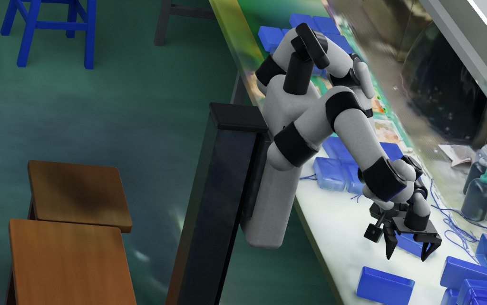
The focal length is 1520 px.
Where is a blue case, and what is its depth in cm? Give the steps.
Position in the image: (374, 286)
Edge pixels: (358, 280), (411, 295)
Size in pixels = √((411 - 358)² + (295 - 280)²) = 55 px
True size ≈ 14.2 cm
Distance from the camera = focal length · true size / size in pixels = 1520 · 14.2 / 55 = 392.4 cm
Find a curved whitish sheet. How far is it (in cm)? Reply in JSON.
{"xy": [454, 154], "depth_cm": 478.5}
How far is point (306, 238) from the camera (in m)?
5.70
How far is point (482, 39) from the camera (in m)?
4.62
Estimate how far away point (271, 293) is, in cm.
531.2
